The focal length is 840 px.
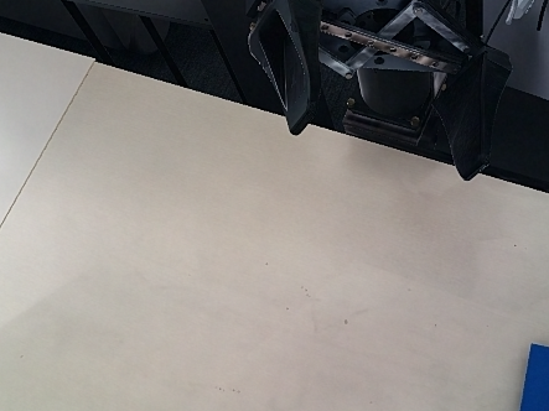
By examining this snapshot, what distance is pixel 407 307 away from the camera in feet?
2.658

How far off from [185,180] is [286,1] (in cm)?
50.6

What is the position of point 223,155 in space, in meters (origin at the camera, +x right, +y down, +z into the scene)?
(-0.056, -0.055, 0.928)

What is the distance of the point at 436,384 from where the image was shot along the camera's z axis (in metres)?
0.774

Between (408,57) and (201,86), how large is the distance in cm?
144.4

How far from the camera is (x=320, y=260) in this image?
85.0 centimetres

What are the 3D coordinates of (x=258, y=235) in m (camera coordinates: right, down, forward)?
(-0.017, 0.032, 0.877)

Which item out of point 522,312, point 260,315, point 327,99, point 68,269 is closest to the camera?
point 522,312

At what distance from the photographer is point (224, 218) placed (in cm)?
89.4

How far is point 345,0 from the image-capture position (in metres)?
0.471

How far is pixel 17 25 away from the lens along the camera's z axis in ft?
6.930

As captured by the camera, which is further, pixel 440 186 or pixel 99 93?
pixel 99 93

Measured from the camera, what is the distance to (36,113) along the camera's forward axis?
1.012 metres

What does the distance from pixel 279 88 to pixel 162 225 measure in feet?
1.572

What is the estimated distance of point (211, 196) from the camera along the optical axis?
0.910 meters

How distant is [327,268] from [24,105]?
0.439m

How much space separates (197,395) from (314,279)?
161mm

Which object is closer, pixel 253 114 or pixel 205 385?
pixel 205 385

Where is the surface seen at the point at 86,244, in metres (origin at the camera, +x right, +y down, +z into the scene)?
(-0.205, 0.043, 0.918)

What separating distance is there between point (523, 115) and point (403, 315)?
0.779ft

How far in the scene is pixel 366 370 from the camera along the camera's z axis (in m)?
0.793

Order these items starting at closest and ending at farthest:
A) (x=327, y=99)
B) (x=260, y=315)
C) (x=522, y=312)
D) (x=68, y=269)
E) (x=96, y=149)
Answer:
(x=522, y=312), (x=260, y=315), (x=68, y=269), (x=96, y=149), (x=327, y=99)

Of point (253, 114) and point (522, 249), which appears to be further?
point (253, 114)
